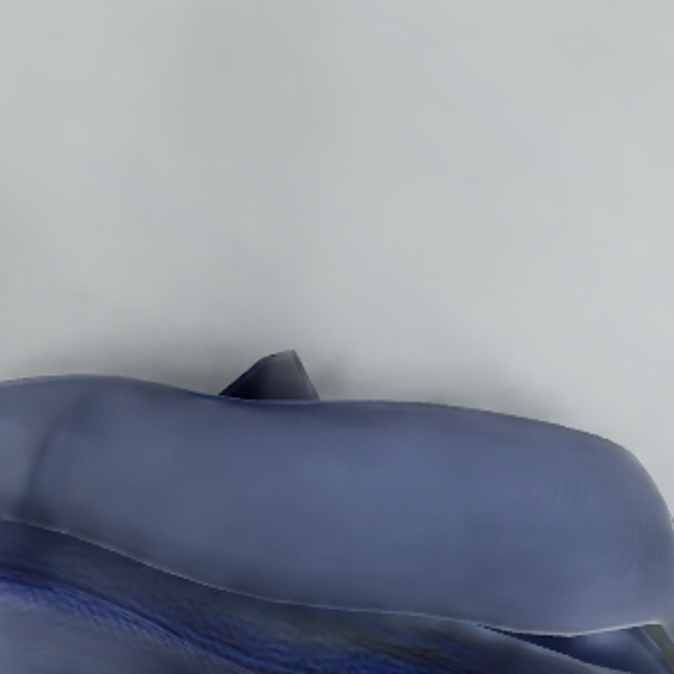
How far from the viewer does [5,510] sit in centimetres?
8.4

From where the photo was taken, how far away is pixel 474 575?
89mm

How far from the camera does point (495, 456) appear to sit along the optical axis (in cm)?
10.3

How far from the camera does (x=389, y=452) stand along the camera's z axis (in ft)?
0.314

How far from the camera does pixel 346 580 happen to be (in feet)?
0.269

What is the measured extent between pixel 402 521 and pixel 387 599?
13 mm

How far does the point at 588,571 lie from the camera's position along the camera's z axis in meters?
0.098

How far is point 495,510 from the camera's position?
9.6cm

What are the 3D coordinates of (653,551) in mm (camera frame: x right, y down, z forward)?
(60, 44, 106)

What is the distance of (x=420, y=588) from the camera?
3.34 inches

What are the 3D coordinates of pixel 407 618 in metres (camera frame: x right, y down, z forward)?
(0.013, 0.058, 0.102)

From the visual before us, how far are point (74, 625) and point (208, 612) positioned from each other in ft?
0.067

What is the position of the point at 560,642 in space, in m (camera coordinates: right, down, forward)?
(0.062, 0.090, 0.151)

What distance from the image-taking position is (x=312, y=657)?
0.250ft
